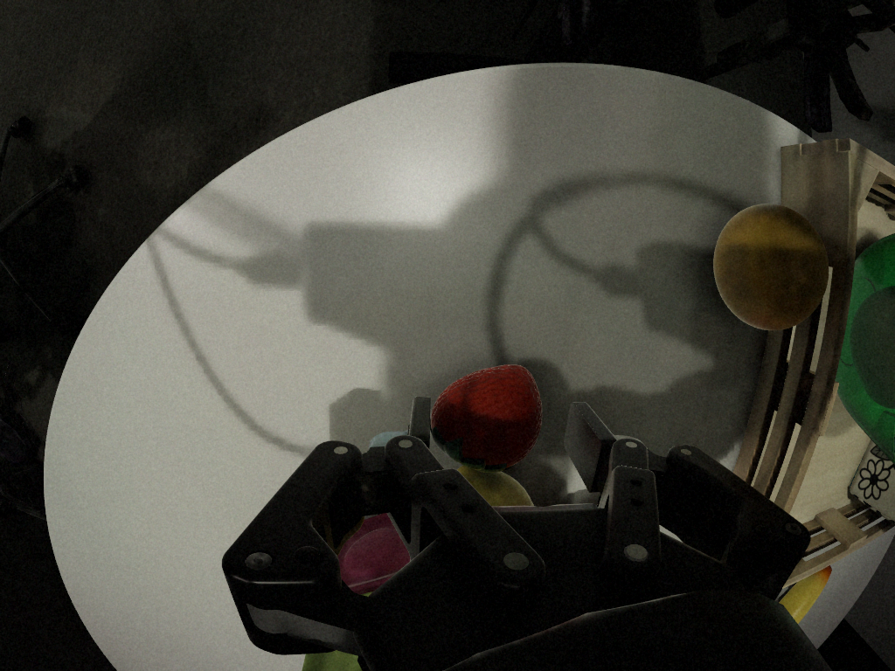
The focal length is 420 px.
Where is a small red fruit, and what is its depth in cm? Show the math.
Location: (490, 431)
Edges: (431, 435), (541, 407)
Size in pixels = sqrt((541 - 431)^2 + (435 - 407)^2) = 114 px
Actual size: about 4.5 cm
Depth = focal length * actual size / size in pixels = 420 * 4.5 / 114 = 16.6 cm
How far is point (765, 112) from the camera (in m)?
0.167
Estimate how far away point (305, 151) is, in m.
0.164
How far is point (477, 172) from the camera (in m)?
0.171
